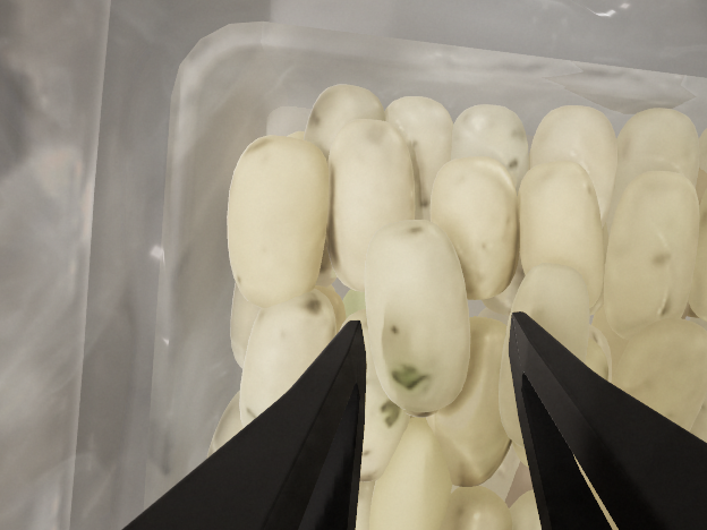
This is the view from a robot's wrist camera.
**Question:** Depth ordering question: the clear tray at x=611, y=84 in front of the cream dough ball at x=400, y=265 relative to the camera?
A. No B. Yes
**Answer:** A. No

**Question:** Tell me how far into the scene the spot at x=664, y=518 sits, measured from the camera.
A. 8.4 centimetres B. 4.1 centimetres
**Answer:** B. 4.1 centimetres

**Question:** Is the distance from the camera to the spot at x=250, y=168 greater than the distance to the spot at x=244, y=504?
A. Yes B. No
**Answer:** A. Yes

**Question:** From this vantage point, how far off is the spot at x=269, y=379?
A. 33.5 centimetres B. 15.9 centimetres
**Answer:** B. 15.9 centimetres

**Question:** Measure the cream dough ball at x=400, y=265 to the clear tray at x=611, y=84, straight line.
A. 11.3 centimetres B. 6.0 centimetres
**Answer:** A. 11.3 centimetres

**Question:** How far does the camera sit from the spot at x=518, y=168?
A. 9.1 centimetres B. 15.6 centimetres
**Answer:** B. 15.6 centimetres

